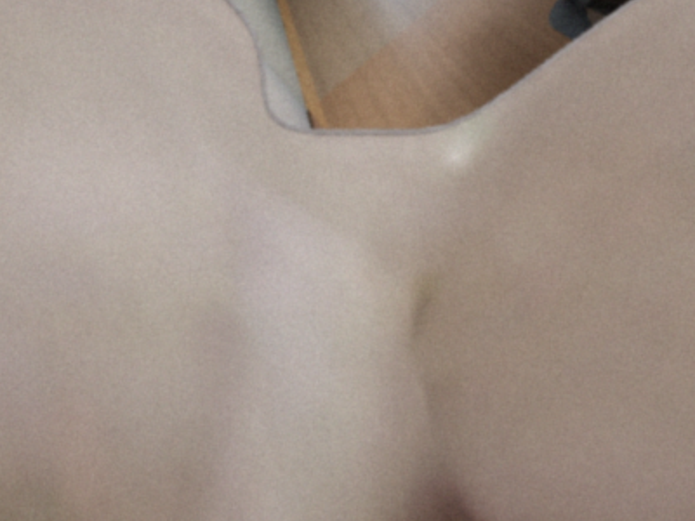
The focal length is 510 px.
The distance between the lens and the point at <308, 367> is 309 millimeters.
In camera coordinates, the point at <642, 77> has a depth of 359 millimeters.
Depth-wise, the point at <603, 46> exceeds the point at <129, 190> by 105 millimeters.
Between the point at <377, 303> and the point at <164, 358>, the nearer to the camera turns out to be the point at <164, 358>.
